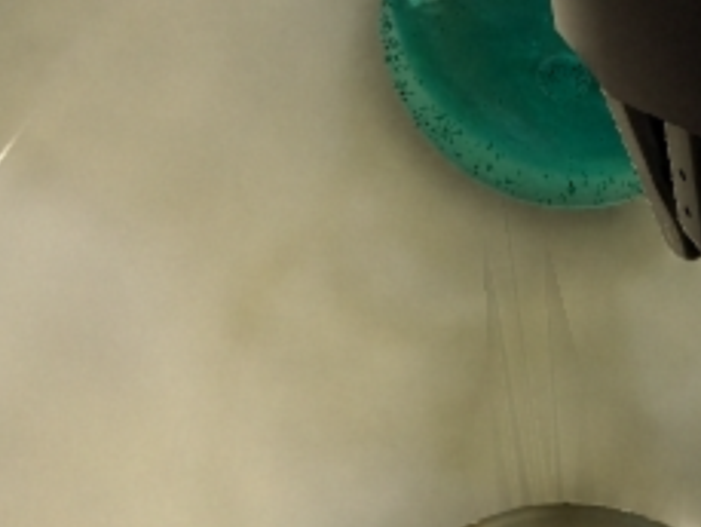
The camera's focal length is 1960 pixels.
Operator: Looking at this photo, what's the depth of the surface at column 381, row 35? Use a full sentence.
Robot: The image puts the surface at column 381, row 35 at a depth of 50.3 cm.
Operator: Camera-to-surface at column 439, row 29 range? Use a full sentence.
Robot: The surface at column 439, row 29 sits 46.7 cm from the camera.
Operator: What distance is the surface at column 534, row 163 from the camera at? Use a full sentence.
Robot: In camera coordinates, the surface at column 534, row 163 has a depth of 46.5 cm.
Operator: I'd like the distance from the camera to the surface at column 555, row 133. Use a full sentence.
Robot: The range from the camera to the surface at column 555, row 133 is 46.2 cm.
